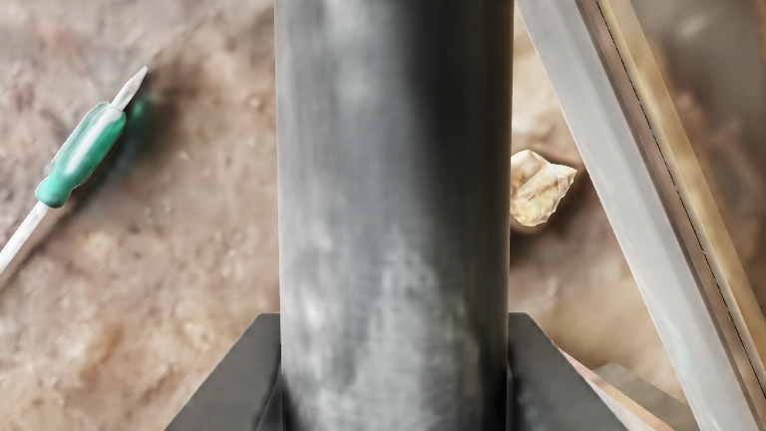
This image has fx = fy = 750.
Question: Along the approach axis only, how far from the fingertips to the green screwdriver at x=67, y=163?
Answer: 25.1 cm.

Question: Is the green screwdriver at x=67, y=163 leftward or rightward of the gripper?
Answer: Left.

